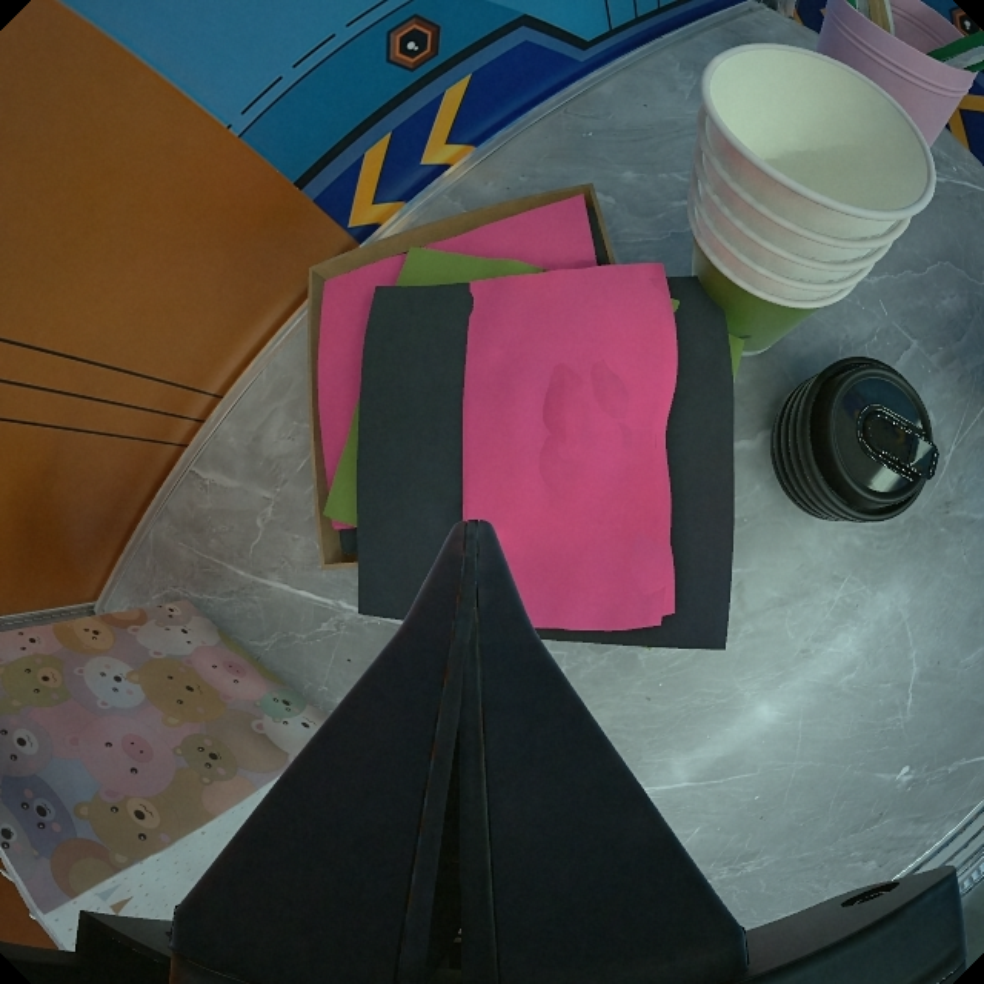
Along the direction of approach, how far does the paper cup @ <812, 274> lie ahead of the tips? Use centimetres. Just the number.
9

Along the direction of approach, how far does the pink rectangular sheet @ <575, 468> lie ahead of the tips? Use centimetres. Just the number.
10

Along the direction of approach, how far does pixel <146, 345> lie ahead of the tips? Use centimetres. Just the number.
24

Along the direction of approach, how far does the black rectangular sheet @ <391, 551> lie ahead of the tips? Use centimetres. Just the number.
10

Along the direction of approach, how far does pixel <378, 185> lie ahead of the tips? Use centimetres. Just the number.
35

Along the direction of approach, how far does pixel <25, 395> lie ahead of the tips? Use centimetres. Just the number.
15

If the jaws kept going straight ahead, would they pass within 3 cm of the pink rectangular sheet @ <575, 468>? (yes/no)
no

What lateral correction lines the TCP up with pixel <378, 185>? Use centimetres. Just the number. Positive means right.
-9

